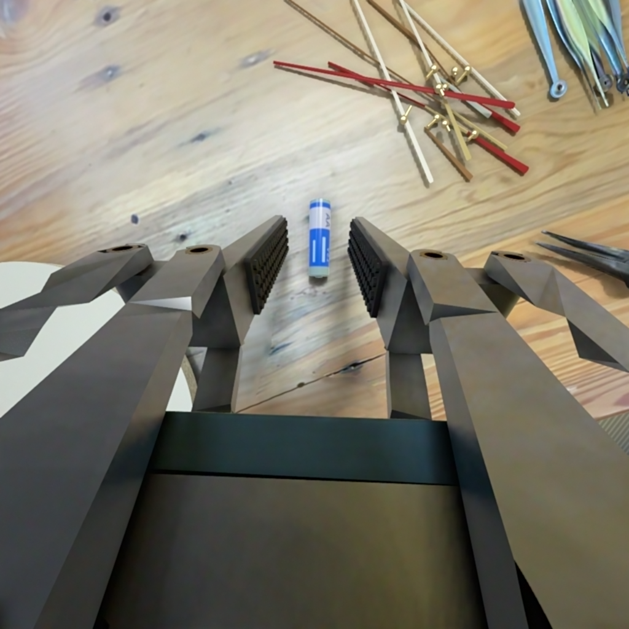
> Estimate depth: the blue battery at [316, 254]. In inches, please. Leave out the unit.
5.3
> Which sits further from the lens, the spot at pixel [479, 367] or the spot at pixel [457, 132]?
spot at pixel [457, 132]
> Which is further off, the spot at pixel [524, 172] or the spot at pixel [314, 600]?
spot at pixel [524, 172]
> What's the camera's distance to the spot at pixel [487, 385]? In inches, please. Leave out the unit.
0.7
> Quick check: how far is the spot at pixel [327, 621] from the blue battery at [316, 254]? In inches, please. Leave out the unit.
5.3
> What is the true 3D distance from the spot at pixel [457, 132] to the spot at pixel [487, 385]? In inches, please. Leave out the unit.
7.2
